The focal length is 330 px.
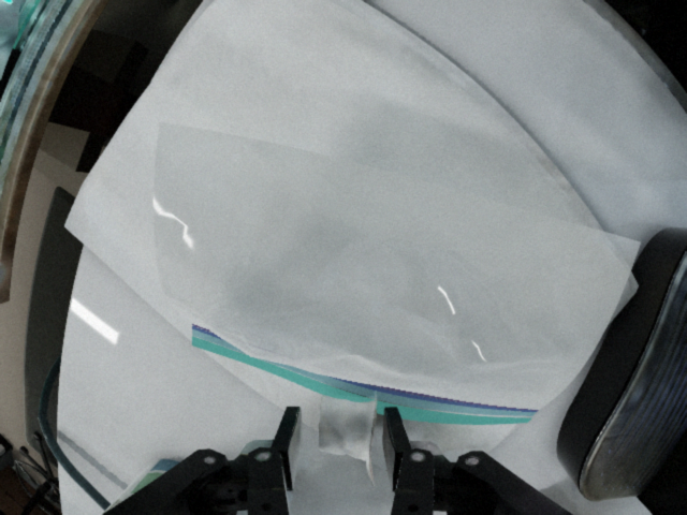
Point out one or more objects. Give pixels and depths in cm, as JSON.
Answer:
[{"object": "dark teal cable", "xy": [88, 486], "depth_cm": 15.9}, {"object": "clear plastic bag", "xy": [280, 218], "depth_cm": 9.0}, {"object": "small whitish square", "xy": [349, 420], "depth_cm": 13.7}]

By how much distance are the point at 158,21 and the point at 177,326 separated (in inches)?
52.78

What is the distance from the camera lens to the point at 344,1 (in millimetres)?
129

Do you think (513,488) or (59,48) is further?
(59,48)

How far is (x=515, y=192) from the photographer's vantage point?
145mm

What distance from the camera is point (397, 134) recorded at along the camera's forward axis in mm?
141

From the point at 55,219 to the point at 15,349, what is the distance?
0.84 metres

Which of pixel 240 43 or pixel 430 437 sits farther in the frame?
pixel 430 437

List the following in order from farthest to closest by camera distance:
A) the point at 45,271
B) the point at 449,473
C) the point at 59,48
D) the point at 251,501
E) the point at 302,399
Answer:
the point at 45,271 → the point at 59,48 → the point at 302,399 → the point at 449,473 → the point at 251,501

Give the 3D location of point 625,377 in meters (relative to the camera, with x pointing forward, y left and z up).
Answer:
(0.128, -0.154, -0.065)

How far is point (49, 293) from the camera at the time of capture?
1032 millimetres

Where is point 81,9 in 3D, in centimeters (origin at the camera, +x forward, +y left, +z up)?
(22.6, 30.9, 29.3)

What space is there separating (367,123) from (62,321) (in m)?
1.55

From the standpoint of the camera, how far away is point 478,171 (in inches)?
5.66

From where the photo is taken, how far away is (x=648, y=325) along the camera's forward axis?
12.4 cm

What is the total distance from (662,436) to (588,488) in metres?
0.07

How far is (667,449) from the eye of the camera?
131 mm

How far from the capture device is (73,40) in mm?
238
